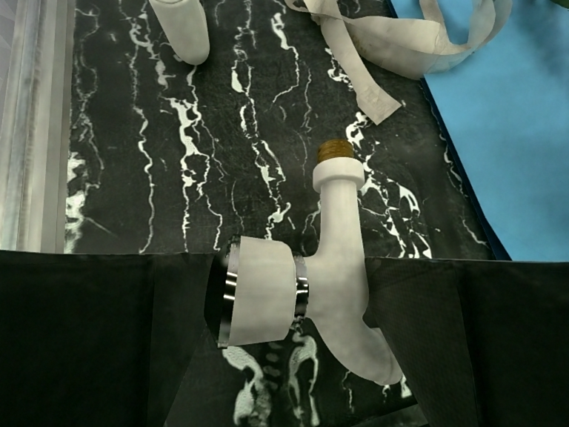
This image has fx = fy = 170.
Query: Estimate how far the cream ribbon @ (x=350, y=38) lies from the white tap @ (x=283, y=293) in the physical scene. (in meters) Answer in JSON.
Result: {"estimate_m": 0.252}
Query: How far away does the white tap @ (x=283, y=293) sit from the point where this was shot, in meters? Answer in JSON.
Result: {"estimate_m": 0.056}
Query: How far is the spot at pixel (x=357, y=210) from where the picture was taken, in meters? Answer in JSON.
Result: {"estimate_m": 0.087}
